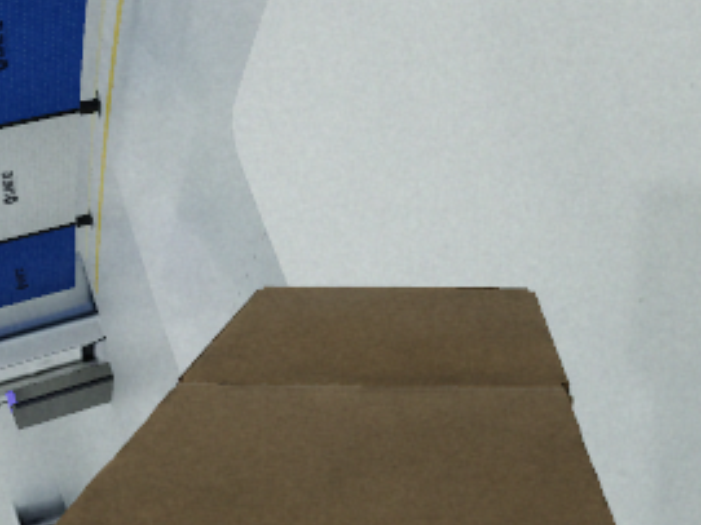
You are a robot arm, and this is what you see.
Estimate depth: pixel 247,376. No need to be exact.
17 centimeters
Estimate depth: pixel 541,259. No need to be exact.
41 centimeters
Estimate depth: pixel 624,278. No need to be exact.
36 centimeters
Estimate depth: pixel 536,435. No need to be exact.
13 centimeters
Estimate depth: pixel 619,153. No need to be exact.
35 centimeters
Estimate depth: pixel 523,107. No need to be exact.
40 centimeters
